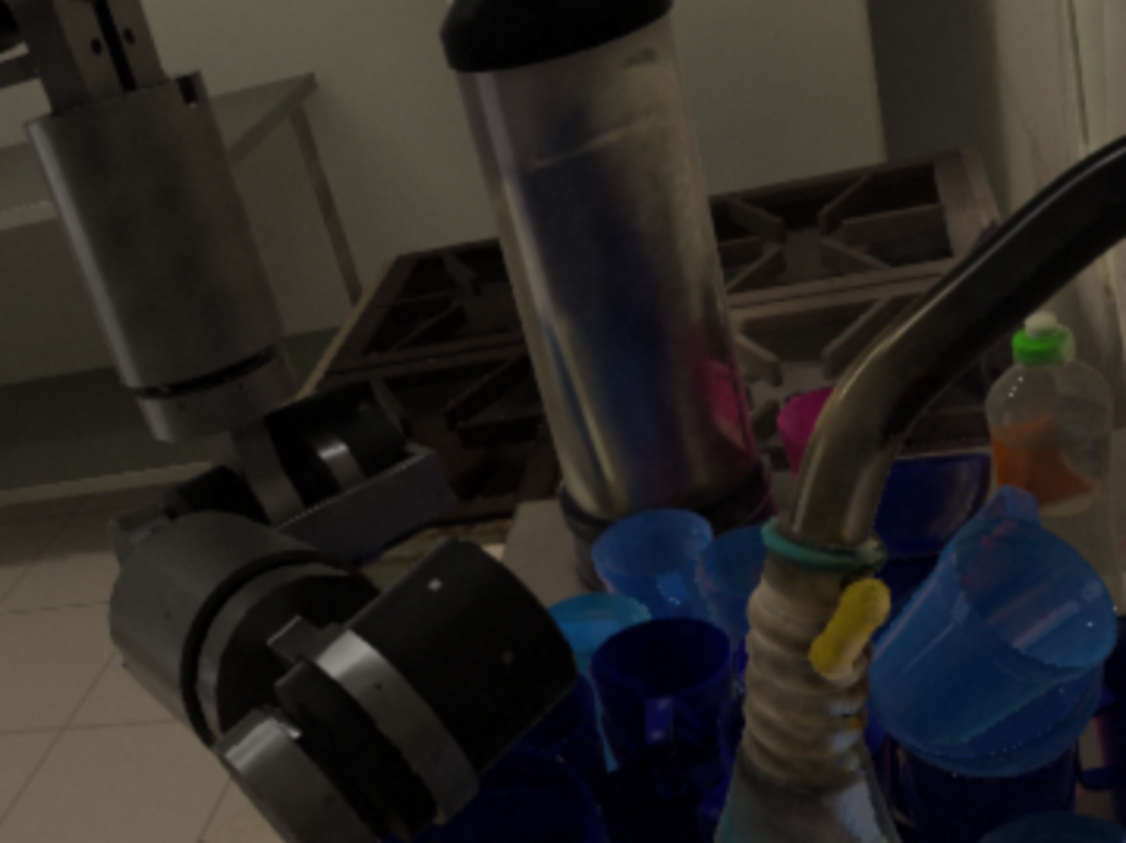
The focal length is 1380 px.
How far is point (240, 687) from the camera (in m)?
0.478
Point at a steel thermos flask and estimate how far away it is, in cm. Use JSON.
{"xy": [624, 410], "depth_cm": 94.5}
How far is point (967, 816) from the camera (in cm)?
65.0
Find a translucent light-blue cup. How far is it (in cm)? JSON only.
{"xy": [1036, 614], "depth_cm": 63.9}
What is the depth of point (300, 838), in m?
0.402
